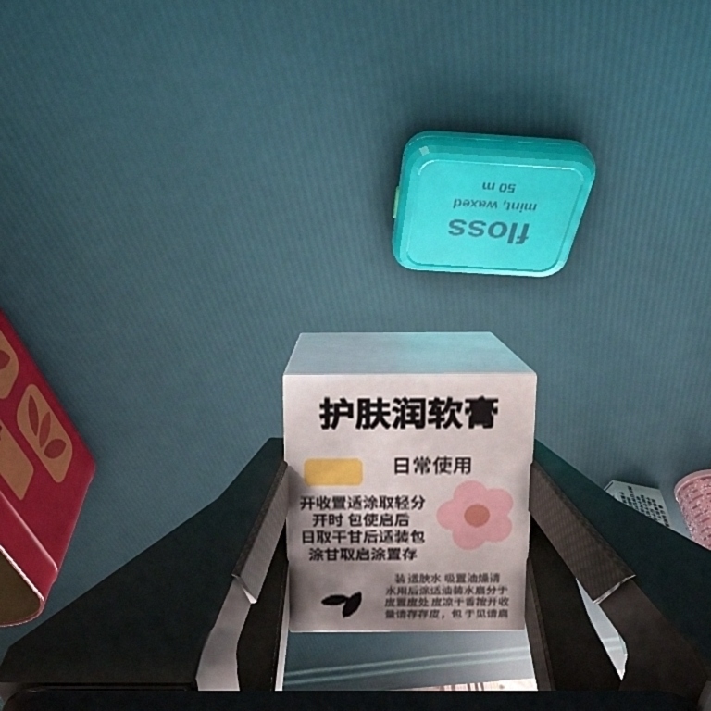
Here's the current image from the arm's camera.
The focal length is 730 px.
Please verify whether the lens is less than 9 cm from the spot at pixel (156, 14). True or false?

false

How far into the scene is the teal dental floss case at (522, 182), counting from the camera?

19.6 cm

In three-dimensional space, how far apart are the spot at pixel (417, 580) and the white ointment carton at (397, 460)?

2.4 cm

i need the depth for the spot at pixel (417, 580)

13.7 cm

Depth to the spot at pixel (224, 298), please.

23.9 cm

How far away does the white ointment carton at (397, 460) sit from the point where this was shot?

13.2 cm

